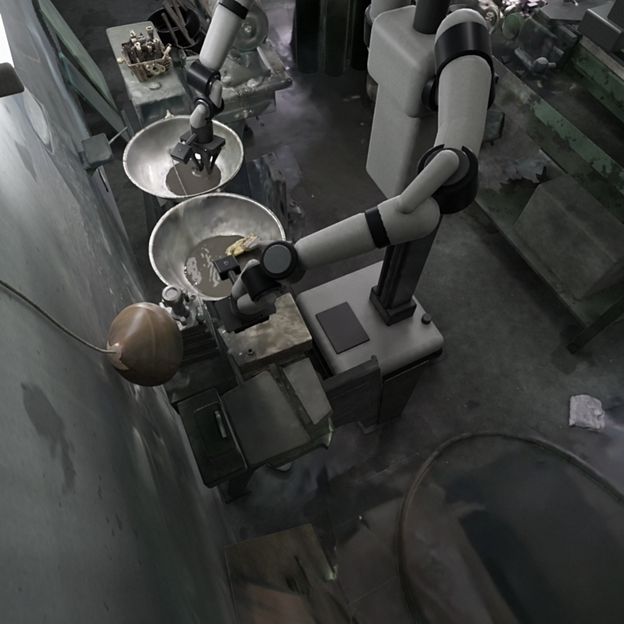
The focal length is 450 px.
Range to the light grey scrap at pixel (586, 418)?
1.83 metres
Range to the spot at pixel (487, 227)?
2.34 metres
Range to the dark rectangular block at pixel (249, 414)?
0.95 metres
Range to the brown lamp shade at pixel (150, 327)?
0.76 metres
